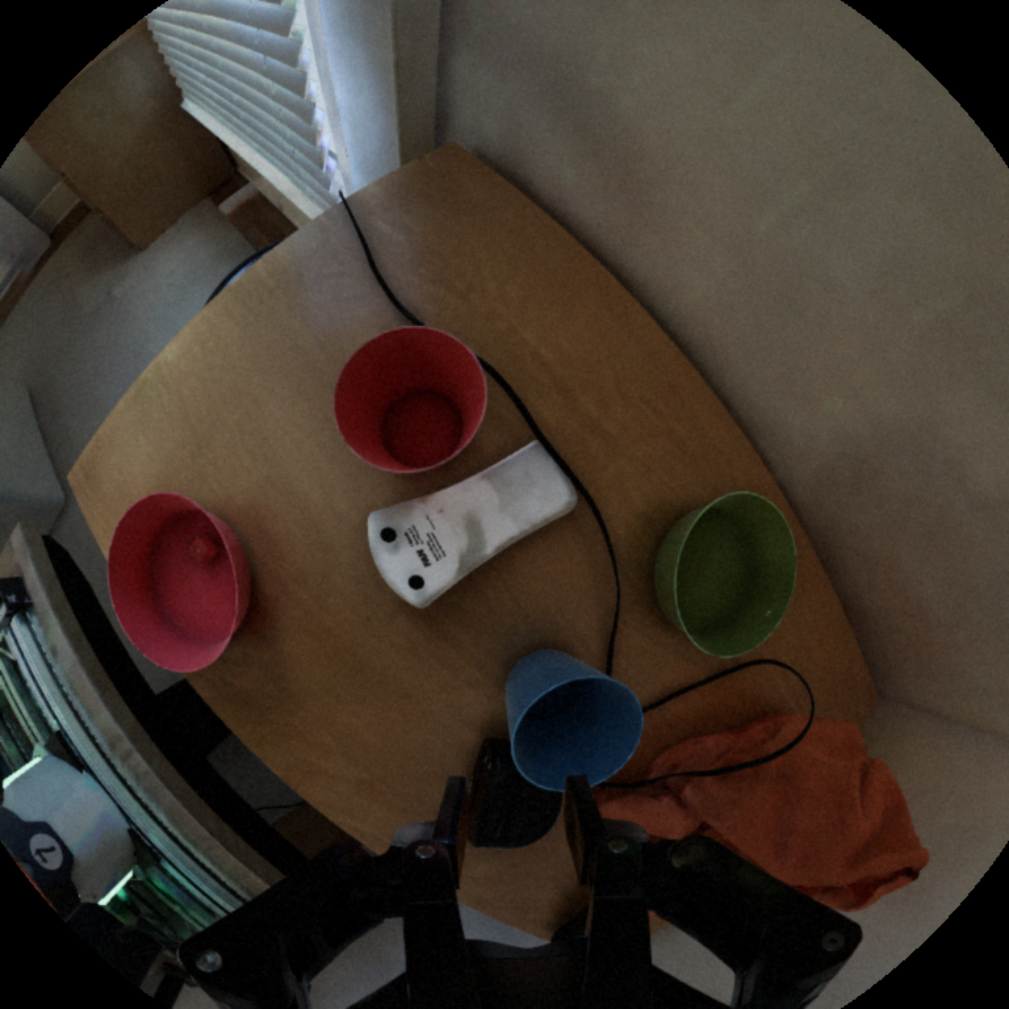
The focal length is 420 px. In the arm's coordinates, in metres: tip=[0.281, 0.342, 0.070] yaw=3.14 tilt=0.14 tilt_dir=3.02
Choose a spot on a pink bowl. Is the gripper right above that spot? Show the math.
Pink bowl: pixel (156, 539)
Going straight down, the gripper lands at: (479, 660)
Gap right in the image ≈ -0.251 m
Gap up in the image ≈ 0.083 m
Image right, in the arm's axes = (cos(yaw), sin(yaw)) = (cos(3.14), sin(3.14)) = (-1.000, 0.002)
Image up, in the arm's axes = (-sin(yaw), cos(yaw)) = (-0.002, -1.000)
Move = gap right × image right + gap up × image up = -0.251 × (-1.000, 0.002) + 0.083 × (-0.002, -1.000) = (0.251, -0.084) m
Goal = tip + move = (0.281, 0.342) + (0.251, -0.084) = (0.532, 0.258) m
Length of the move = √(0.251² + (-0.084)²) = 0.265 m
Lined up (within 0.02 m)? 0.265 ≥ 0.02, so no
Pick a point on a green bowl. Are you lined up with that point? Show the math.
Green bowl: pixel (727, 556)
Going straight down, the gripper lands at: (479, 660)
Gap right in the image ≈ 0.201 m
Gap up in the image ≈ 0.068 m
Image right, in the arm's axes = (cos(yaw), sin(yaw)) = (cos(3.14), sin(3.14)) = (-1.000, 0.002)
Image up, in the arm's axes = (-sin(yaw), cos(yaw)) = (-0.002, -1.000)
Move = gap right × image right + gap up × image up = 0.201 × (-1.000, 0.002) + 0.068 × (-0.002, -1.000) = (-0.201, -0.068) m
Goal = tip + move = (0.281, 0.342) + (-0.201, -0.068) = (0.080, 0.274) m
Length of the move = √((-0.201)² + (-0.068)²) = 0.212 m
Lined up (within 0.02 m)? 0.212 ≥ 0.02, so no
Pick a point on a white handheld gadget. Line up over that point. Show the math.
White handheld gadget: pixel (418, 539)
Going straight down, the gripper lands at: (479, 660)
Gap right in the image ≈ -0.038 m
Gap up in the image ≈ 0.089 m
Image right, in the arm's axes = (cos(yaw), sin(yaw)) = (cos(3.14), sin(3.14)) = (-1.000, 0.002)
Image up, in the arm's axes = (-sin(yaw), cos(yaw)) = (-0.002, -1.000)
Move = gap right × image right + gap up × image up = -0.038 × (-1.000, 0.002) + 0.089 × (-0.002, -1.000) = (0.038, -0.089) m
Goal = tip + move = (0.281, 0.342) + (0.038, -0.089) = (0.319, 0.253) m
Length of the move = √(0.038² + (-0.089)²) = 0.097 m
Lined up before moving (within 0.02 m)? 0.097 ≥ 0.02, so no
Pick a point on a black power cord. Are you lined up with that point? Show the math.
Black power cord: pixel (754, 763)
Going straight down, the gripper lands at: (479, 660)
Gap right in the image ≈ 0.162 m
Gap up in the image ≈ -0.057 m
Image right, in the arm's axes = (cos(yaw), sin(yaw)) = (cos(3.14), sin(3.14)) = (-1.000, 0.002)
Image up, in the arm's axes = (-sin(yaw), cos(yaw)) = (-0.002, -1.000)
Move = gap right × image right + gap up × image up = 0.162 × (-1.000, 0.002) + (-0.057) × (-0.002, -1.000) = (-0.162, 0.057) m
Goal = tip + move = (0.281, 0.342) + (-0.162, 0.057) = (0.119, 0.399) m
Length of the move = √((-0.162)² + 0.057²) = 0.172 m
Lined up (within 0.02 m)? 0.172 ≥ 0.02, so no
